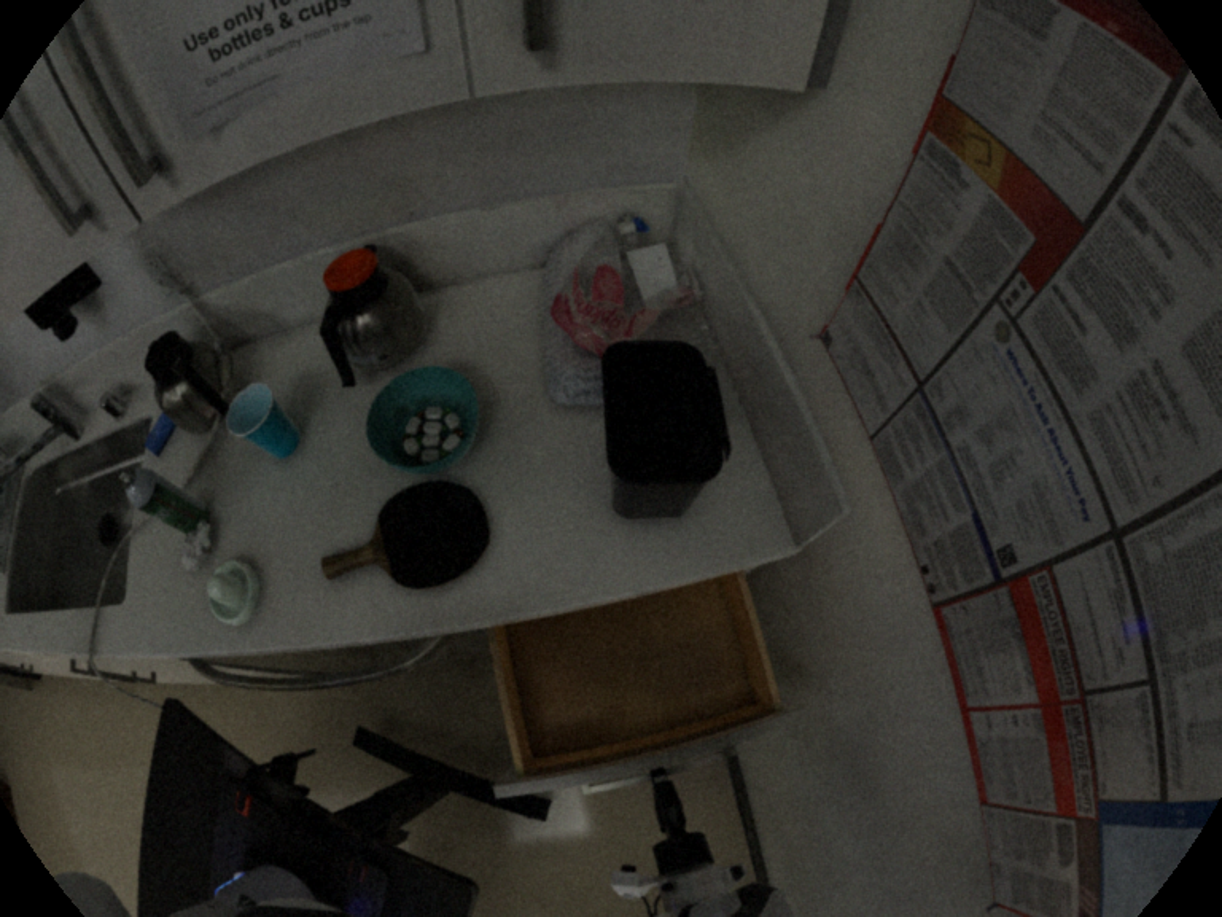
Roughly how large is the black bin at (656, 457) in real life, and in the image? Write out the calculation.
Physical size ≈ 22.5 cm
Opposite edges: (662, 340), (673, 517)
Apparent size = √((673 − 662)² + (517 − 340)²) = 177 px
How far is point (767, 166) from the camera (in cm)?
49.5
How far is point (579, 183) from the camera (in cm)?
72.6
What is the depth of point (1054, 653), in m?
0.219
